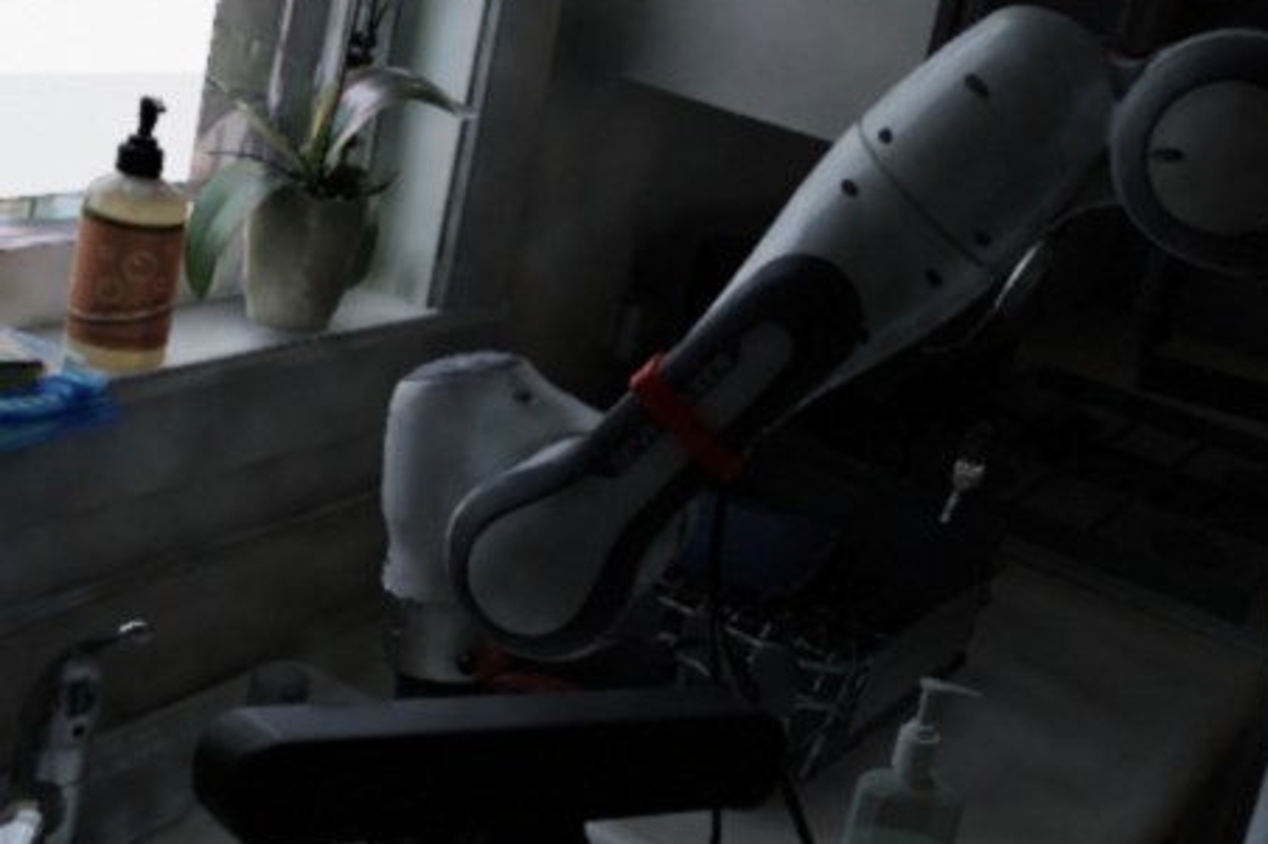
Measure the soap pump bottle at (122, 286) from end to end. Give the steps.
Real size ≈ 12.7 cm
Edges: (111, 369), (139, 176)
Size in the image = √((139 − 111)² + (369 − 176)²) = 195 px
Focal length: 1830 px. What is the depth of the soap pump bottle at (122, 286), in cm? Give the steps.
Depth = focal length × real size ÷ size in the image = 1830 × 12.7 ÷ 195 = 119.2 cm
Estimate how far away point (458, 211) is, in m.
1.475
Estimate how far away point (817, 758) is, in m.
1.408
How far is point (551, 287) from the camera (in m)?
1.689
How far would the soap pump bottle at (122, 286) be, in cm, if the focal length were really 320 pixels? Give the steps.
Depth = focal length × real size ÷ size in the image = 320 × 12.7 ÷ 195 = 20.8 cm
